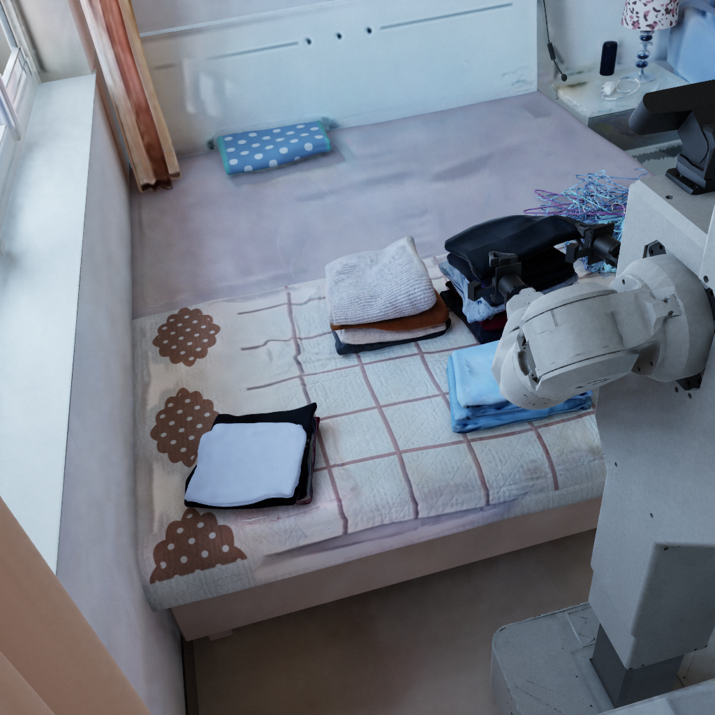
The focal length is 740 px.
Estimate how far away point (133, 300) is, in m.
2.347
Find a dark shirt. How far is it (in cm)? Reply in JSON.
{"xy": [306, 473], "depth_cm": 166.6}
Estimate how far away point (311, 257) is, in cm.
244.1
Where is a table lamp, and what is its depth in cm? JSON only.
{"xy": [635, 12], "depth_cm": 316.4}
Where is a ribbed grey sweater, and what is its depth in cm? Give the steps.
Location: (385, 295)
Endpoints: (326, 302), (427, 270)
Apparent size = sqrt((427 - 326)^2 + (302 - 270)^2) = 106 px
Physical size ≈ 28.1 cm
Distance from the camera = focal length * physical size / apparent size = 740 * 28.1 / 106 = 196.2 cm
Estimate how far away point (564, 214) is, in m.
2.371
